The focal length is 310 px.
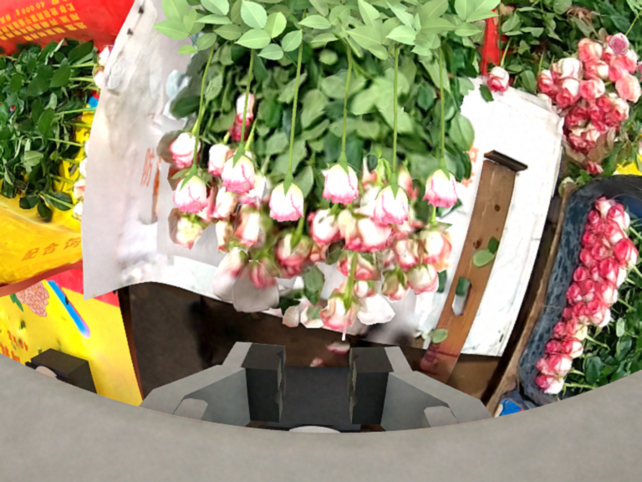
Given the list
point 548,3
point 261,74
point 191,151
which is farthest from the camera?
point 548,3

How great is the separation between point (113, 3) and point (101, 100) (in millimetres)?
161

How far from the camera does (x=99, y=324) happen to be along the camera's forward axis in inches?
19.40

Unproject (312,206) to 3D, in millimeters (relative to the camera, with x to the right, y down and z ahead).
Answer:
(-13, -50, 438)

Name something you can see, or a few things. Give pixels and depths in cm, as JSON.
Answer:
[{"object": "wooden measuring board", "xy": [503, 179], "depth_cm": 52.6}]

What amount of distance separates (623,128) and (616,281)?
0.29 m

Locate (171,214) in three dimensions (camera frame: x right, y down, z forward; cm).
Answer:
(-26.1, -4.6, 49.2)

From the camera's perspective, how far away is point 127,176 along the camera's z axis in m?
0.44

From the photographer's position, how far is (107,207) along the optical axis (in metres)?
0.40

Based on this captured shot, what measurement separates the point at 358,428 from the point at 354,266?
0.822 ft

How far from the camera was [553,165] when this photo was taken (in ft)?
1.71

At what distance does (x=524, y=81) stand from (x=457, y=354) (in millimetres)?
609

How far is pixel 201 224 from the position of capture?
48.3 cm

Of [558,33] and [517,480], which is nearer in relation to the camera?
[517,480]

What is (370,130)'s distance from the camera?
35.0 centimetres

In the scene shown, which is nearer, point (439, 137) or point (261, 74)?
point (261, 74)

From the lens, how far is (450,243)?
44.7 cm

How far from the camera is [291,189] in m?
0.33
